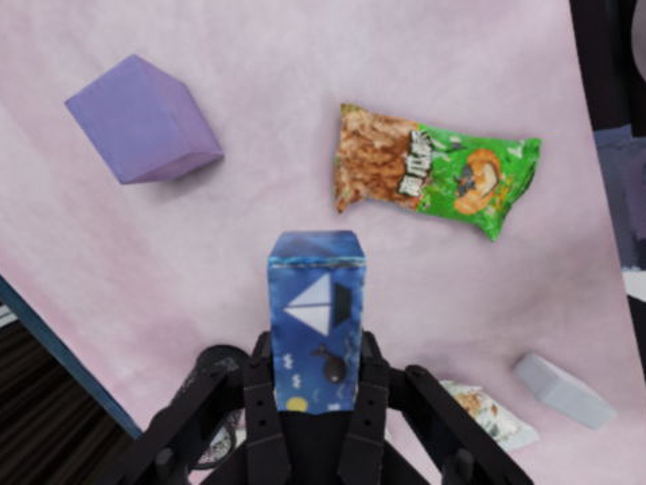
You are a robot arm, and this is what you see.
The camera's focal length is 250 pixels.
Compared with the point at (544, 332), is the purple cube seen at (150, 116) farther from the camera?
A. No B. Yes
Answer: A.
Farther one, the point at (498, 183) or the blue box seen at (331, 263)?
A. the blue box seen at (331, 263) B. the point at (498, 183)
Answer: B.
The point at (498, 183) and the blue box seen at (331, 263): distance?
A. 44.9 centimetres B. 31.5 centimetres C. 22.1 centimetres D. 64.0 centimetres
Answer: C.
The point at (39, 144) is how far from the camera?
A. 12.9 centimetres B. 26.3 centimetres
Answer: B.
So which is further, the point at (621, 140) or the point at (419, 222)?
A. the point at (621, 140) B. the point at (419, 222)
Answer: A.
How far back from the lens is the point at (508, 266)?
A. 64.8 centimetres B. 30.1 centimetres
Answer: B.
